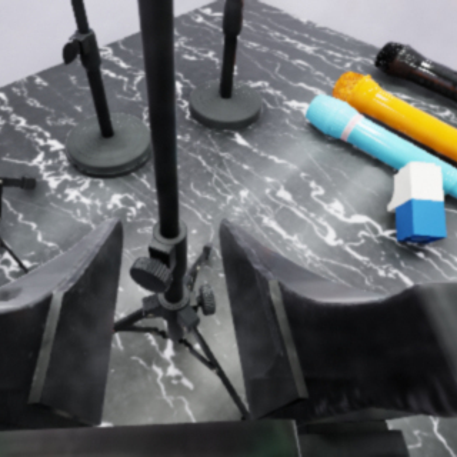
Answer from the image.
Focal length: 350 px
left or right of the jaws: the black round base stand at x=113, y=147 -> left
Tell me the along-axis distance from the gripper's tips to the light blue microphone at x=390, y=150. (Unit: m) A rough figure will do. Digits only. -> 0.22
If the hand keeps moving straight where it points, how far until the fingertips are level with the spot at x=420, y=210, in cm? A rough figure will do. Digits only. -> 12
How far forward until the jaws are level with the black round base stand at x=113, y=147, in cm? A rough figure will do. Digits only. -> 24
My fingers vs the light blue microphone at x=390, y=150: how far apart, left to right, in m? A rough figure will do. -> right: 0.27
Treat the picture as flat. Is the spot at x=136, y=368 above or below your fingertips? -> below
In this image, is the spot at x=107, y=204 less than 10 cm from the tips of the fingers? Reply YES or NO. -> NO
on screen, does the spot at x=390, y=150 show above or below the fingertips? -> above
